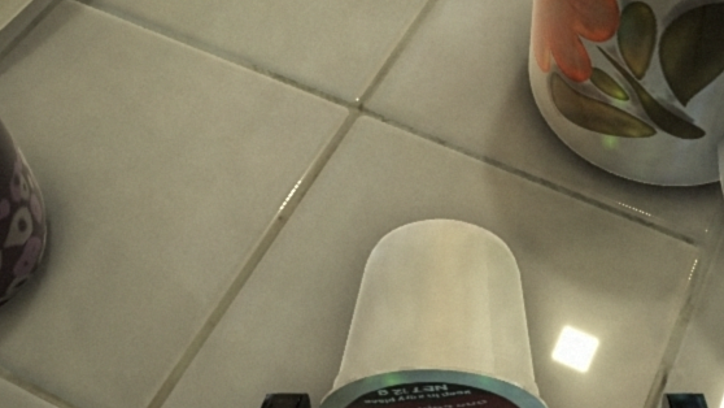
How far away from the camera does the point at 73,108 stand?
0.244 meters

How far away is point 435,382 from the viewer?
0.135m

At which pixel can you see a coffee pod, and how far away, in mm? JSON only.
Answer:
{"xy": [410, 393], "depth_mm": 138}

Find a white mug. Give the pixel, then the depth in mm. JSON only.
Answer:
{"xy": [719, 59], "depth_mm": 151}

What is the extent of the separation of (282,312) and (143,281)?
0.039 metres

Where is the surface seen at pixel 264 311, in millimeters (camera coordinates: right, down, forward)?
(-25, 29, 198)

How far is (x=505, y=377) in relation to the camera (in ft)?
0.447

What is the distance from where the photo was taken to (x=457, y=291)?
0.148 meters

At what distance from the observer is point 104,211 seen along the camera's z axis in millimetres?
222

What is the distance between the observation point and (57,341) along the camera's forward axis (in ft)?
0.666

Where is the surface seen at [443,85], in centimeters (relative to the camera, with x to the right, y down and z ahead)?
(2.6, -3.7, 22.8)

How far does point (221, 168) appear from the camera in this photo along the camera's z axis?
8.82 inches

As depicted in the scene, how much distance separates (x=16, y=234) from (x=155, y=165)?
1.69 inches

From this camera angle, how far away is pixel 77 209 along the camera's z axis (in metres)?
0.224
